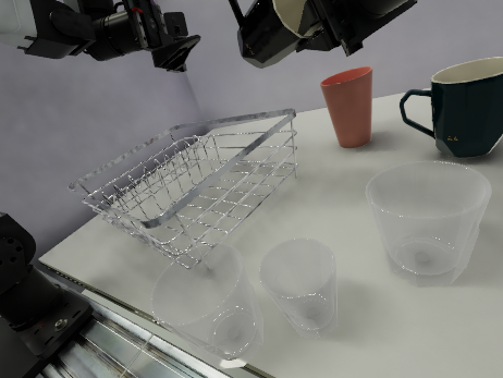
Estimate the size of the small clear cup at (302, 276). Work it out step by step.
True size ≈ 8.3 cm
Edges: (277, 244), (337, 321)
Size in pixels = √((337 - 277)² + (321 - 244)²) = 98 px
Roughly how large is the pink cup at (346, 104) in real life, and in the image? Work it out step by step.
True size ≈ 14.5 cm
Edges: (346, 71), (346, 148)
Size in pixels = 148 - 71 = 77 px
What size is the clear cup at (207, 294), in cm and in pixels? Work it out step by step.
True size ≈ 11.1 cm
Edges: (169, 263), (263, 338)
Size in pixels = √((263 - 169)² + (338 - 263)²) = 120 px
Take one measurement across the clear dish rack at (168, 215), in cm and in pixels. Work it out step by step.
True size ≈ 35.2 cm
Edges: (117, 228), (294, 129)
Size in pixels = √((294 - 117)² + (228 - 129)²) = 203 px
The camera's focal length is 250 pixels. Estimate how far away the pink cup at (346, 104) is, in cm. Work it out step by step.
Distance from the camera = focal length × true size / size in pixels = 250 × 14.5 / 77 = 47.1 cm
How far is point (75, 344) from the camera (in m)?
0.319
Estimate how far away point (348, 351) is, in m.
0.211
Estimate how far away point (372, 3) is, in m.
0.234
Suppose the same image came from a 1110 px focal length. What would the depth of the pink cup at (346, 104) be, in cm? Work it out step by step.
Distance from the camera = focal length × true size / size in pixels = 1110 × 14.5 / 77 = 209.0 cm
